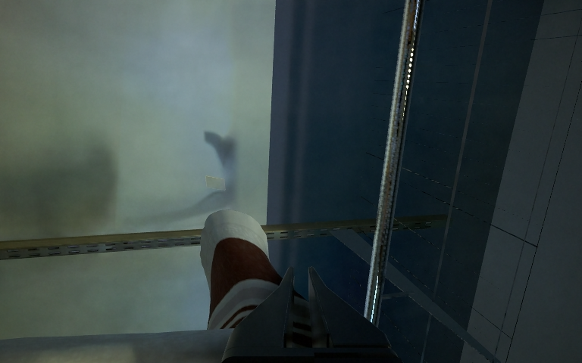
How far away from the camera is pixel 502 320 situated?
38.88 inches

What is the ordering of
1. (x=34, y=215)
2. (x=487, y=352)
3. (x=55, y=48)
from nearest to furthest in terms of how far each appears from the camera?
(x=487, y=352), (x=55, y=48), (x=34, y=215)

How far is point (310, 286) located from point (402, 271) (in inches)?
33.63

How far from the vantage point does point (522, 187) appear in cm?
91.6

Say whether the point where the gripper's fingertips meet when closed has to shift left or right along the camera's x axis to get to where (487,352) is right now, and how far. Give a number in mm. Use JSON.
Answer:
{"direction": "right", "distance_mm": 251}

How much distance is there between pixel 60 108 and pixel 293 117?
1.412 feet

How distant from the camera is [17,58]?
23.04 inches

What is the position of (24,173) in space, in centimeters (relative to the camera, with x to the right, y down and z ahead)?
(-47.7, -1.4, 63.7)

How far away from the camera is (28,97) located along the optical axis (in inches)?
23.85

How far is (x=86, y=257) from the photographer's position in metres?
0.710

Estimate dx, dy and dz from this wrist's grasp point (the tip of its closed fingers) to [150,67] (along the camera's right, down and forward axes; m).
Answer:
(-0.262, -0.262, 0.444)

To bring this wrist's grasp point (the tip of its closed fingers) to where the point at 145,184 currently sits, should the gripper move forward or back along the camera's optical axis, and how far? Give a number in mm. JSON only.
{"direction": "forward", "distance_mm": 501}

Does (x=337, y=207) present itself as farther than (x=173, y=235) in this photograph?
Yes

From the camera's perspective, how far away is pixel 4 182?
631 mm

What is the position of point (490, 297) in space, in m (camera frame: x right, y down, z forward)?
(0.574, 0.334, 1.022)

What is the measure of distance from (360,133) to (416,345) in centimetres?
68.9

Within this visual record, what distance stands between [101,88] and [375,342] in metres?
0.665

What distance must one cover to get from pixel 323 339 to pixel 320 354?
22mm

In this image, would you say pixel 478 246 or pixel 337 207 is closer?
pixel 337 207

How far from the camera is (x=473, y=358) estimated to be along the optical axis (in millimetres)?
1091

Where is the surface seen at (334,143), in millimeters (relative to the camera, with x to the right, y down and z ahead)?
(98, -86, 798)

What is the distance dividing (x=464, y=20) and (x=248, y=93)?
0.522 metres

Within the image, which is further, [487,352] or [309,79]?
[309,79]

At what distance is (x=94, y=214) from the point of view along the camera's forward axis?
69.1 centimetres

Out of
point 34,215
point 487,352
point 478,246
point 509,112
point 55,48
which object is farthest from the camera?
point 478,246

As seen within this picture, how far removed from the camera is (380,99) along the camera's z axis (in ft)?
2.621

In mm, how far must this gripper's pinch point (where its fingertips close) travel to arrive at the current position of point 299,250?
659
